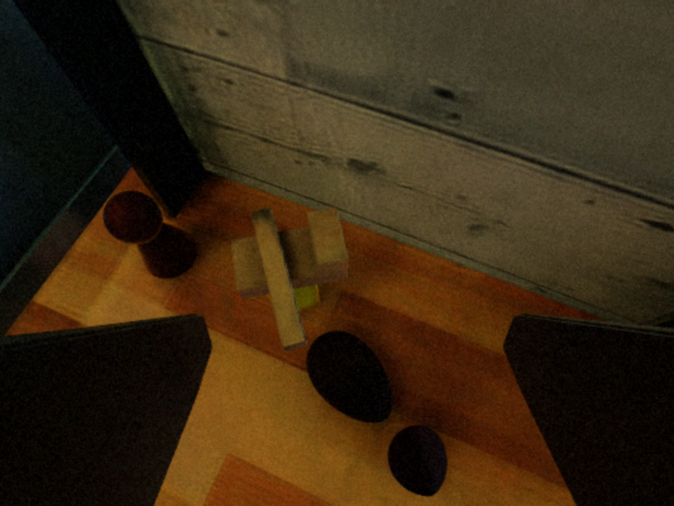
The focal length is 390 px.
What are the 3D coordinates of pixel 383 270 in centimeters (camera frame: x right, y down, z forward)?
(3.3, 1.2, 27.8)

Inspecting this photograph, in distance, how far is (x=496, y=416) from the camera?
0.240 m

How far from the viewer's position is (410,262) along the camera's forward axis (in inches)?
11.02

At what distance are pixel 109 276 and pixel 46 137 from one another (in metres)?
0.132

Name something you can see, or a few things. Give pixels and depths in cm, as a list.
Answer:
- small wooden block [324, 248]: 18.7 cm
- long wooden stick [266, 230]: 19.5 cm
- dark brown egg [328, 358]: 21.7 cm

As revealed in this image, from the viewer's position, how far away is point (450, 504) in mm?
223

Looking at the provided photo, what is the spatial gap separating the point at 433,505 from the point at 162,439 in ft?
0.669

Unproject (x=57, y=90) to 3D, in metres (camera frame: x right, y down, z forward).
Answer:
(-0.217, -0.126, 0.307)

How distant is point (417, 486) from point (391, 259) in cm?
15.0

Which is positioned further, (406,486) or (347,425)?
(347,425)

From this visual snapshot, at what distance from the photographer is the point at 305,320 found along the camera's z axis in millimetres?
265

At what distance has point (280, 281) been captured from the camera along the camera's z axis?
0.185 meters

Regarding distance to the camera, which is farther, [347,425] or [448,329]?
[448,329]

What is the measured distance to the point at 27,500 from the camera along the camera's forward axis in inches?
1.68

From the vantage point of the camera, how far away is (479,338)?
25.9 centimetres

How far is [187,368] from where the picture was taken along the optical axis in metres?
0.083

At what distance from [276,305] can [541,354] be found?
0.401ft

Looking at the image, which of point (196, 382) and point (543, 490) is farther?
point (543, 490)
